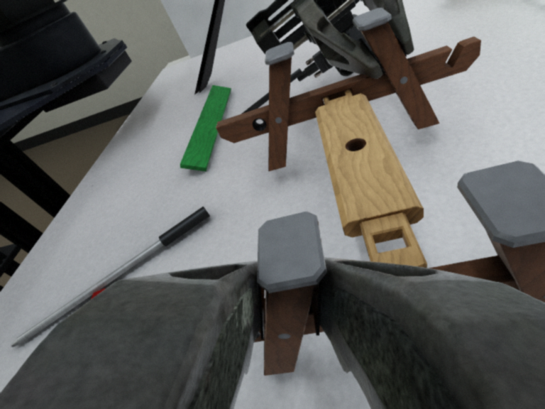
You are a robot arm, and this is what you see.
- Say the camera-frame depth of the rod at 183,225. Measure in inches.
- Around 10.4 in.
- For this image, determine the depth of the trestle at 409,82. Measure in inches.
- Around 8.5 in.
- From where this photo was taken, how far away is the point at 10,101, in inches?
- That's 16.1 in.
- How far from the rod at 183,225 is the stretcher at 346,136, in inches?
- That's roughly 6.2 in.
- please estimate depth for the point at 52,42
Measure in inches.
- I'd estimate 15.2 in.
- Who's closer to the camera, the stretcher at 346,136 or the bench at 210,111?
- Pretty sure it's the stretcher.
